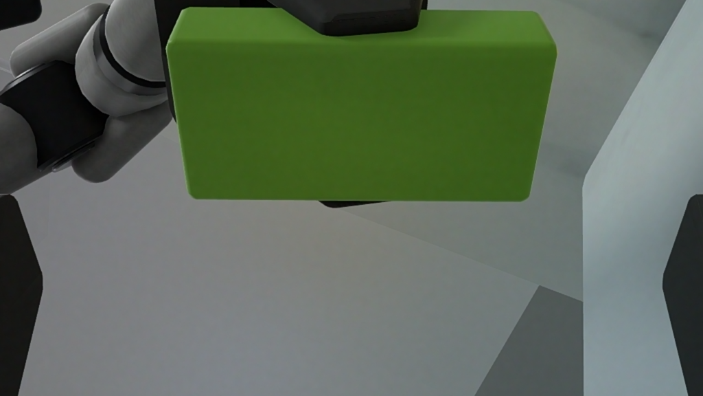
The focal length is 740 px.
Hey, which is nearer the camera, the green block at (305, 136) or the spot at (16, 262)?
The spot at (16, 262).
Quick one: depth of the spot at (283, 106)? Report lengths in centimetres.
11.3 centimeters.
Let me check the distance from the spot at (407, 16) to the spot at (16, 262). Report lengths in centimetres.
6.3 centimeters.
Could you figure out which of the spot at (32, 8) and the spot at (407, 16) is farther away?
The spot at (32, 8).
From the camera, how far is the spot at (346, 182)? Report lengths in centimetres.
12.2 centimeters.
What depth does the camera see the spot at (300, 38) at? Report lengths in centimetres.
10.9 centimeters.
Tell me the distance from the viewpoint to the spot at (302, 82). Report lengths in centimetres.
11.1 centimeters.
